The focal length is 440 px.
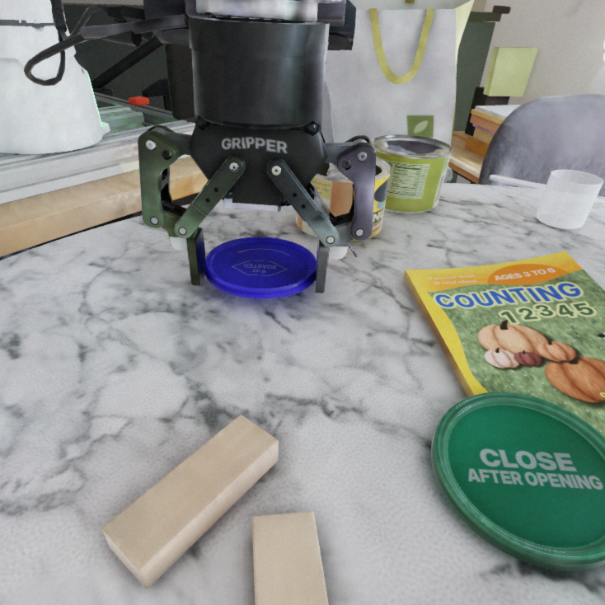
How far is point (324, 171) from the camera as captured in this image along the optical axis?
0.454 m

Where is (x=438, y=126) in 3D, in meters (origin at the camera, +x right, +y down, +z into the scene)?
(0.452, -0.584, 1.517)

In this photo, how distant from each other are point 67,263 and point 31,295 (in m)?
0.050

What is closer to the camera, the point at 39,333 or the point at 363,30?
the point at 39,333

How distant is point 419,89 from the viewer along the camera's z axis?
1451 mm

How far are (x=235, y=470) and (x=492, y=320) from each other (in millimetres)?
206

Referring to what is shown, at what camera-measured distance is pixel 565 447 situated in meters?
0.213

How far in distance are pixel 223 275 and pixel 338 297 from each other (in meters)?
0.087

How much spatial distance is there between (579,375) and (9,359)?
340mm

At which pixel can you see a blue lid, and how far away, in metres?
[257,272], 0.329 metres

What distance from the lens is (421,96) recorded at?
57.56 inches

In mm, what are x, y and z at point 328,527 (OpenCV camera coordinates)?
(11, 96, 183)

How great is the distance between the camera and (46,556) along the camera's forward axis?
0.547 ft

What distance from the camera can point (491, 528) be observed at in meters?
0.178

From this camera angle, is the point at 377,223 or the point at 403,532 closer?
the point at 403,532

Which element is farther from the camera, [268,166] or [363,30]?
[363,30]

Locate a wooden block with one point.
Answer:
[283, 552]

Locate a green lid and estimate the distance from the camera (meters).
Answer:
(567, 476), 0.201 meters

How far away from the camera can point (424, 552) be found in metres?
0.177

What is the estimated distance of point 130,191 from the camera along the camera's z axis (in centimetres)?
58.2

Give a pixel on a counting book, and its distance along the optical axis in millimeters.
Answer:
(555, 352), 277 millimeters
